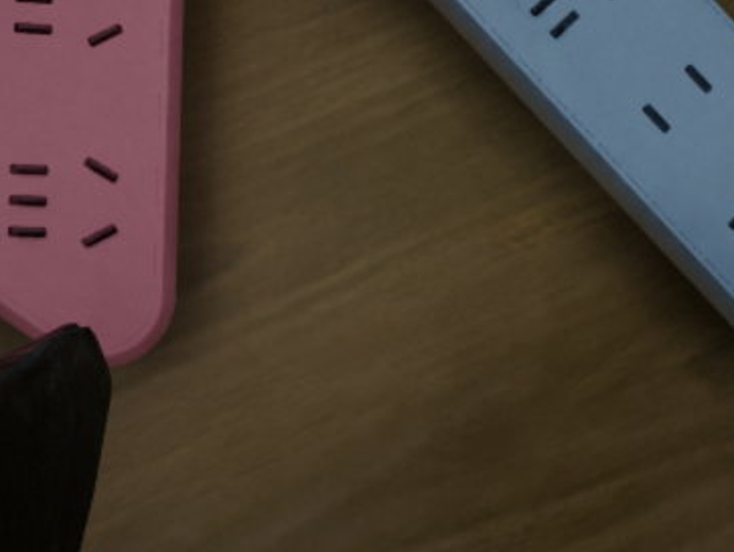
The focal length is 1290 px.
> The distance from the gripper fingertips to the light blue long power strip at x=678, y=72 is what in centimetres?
Around 15.5 centimetres.
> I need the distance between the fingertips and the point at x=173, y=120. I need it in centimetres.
Around 14.7 centimetres.
